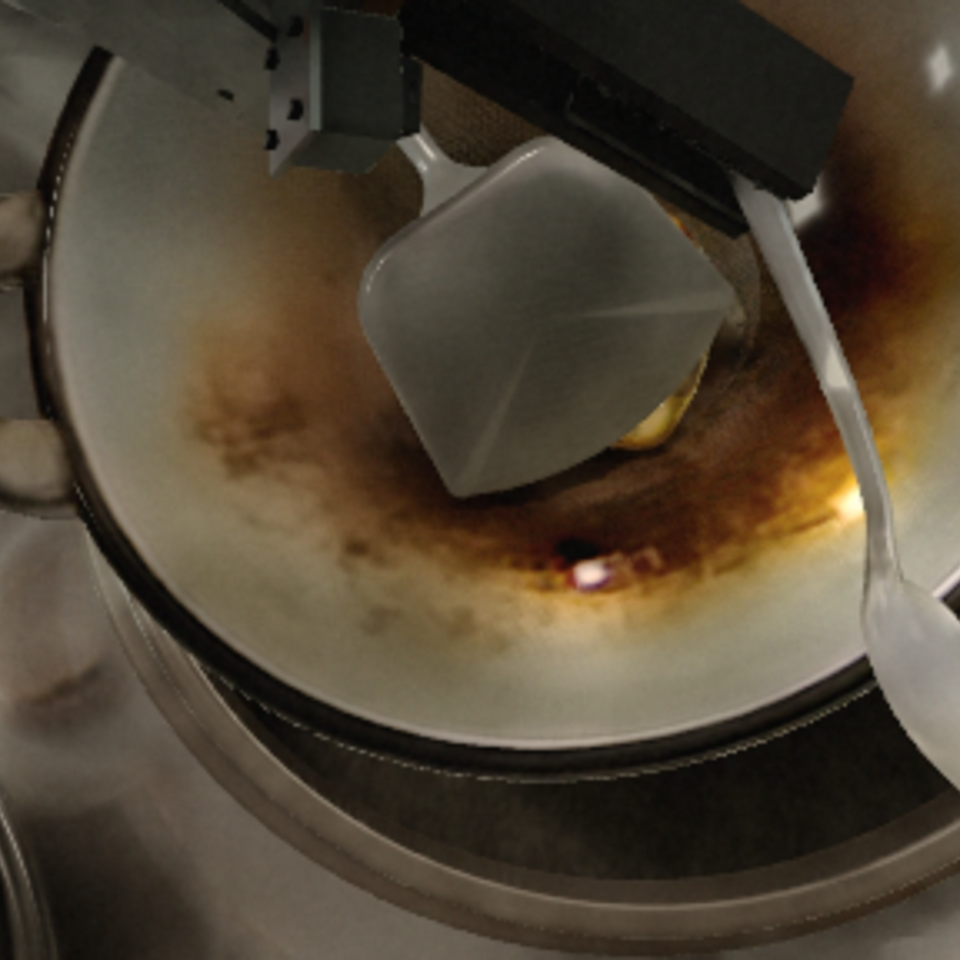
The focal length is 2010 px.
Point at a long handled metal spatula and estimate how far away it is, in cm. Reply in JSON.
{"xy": [535, 281], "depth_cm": 63.1}
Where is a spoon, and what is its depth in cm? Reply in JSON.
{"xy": [901, 625], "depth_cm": 39.9}
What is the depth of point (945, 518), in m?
0.593
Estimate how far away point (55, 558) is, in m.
0.712
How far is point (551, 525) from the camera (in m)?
0.650
